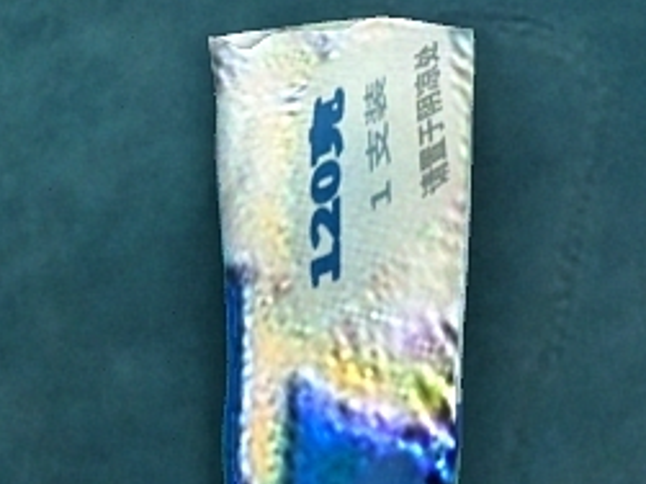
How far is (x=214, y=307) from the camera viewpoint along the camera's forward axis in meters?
0.117

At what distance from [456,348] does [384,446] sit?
0.072 feet

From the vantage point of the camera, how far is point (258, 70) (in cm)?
12.0

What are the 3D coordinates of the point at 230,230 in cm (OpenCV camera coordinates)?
(-1.7, -0.2, 10.8)

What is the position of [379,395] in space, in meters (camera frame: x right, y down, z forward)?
(0.009, 0.025, 0.092)

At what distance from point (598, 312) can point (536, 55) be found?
0.200ft

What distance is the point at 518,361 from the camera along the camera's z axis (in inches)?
4.58

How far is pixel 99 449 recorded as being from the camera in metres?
0.112

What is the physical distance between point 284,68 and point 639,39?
0.299ft

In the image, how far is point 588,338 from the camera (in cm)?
11.7

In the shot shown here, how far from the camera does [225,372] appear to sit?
11.5 centimetres

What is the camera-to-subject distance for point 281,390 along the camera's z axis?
0.095 metres

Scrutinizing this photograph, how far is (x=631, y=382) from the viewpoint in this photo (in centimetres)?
11.6

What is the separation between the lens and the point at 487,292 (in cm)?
11.8

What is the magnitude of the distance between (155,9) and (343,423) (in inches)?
4.00

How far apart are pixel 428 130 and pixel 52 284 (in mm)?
85

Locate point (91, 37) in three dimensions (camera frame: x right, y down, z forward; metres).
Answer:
(-0.055, -0.050, 0.125)

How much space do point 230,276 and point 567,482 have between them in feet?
0.280
